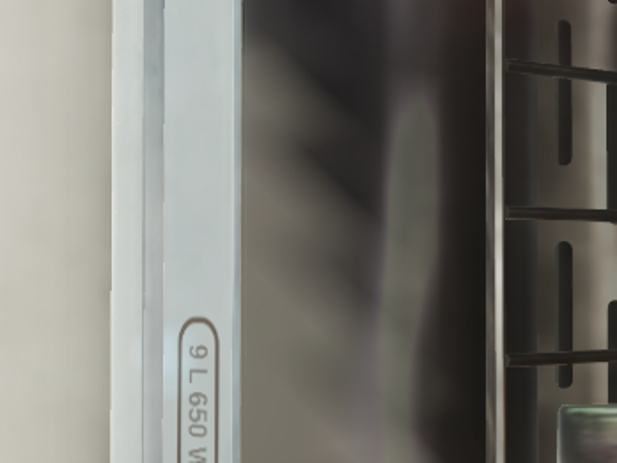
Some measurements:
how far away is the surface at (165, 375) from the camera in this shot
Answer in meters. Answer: Close to 0.290 m.
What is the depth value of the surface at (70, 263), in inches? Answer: 13.1 in, roughly.
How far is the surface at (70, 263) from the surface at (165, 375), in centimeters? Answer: It comes to 4.8 cm.
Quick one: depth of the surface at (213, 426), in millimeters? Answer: That's 282 mm.
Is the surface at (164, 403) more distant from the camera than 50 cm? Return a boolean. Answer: False
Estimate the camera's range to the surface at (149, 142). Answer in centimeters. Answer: I'd estimate 29.5 cm.
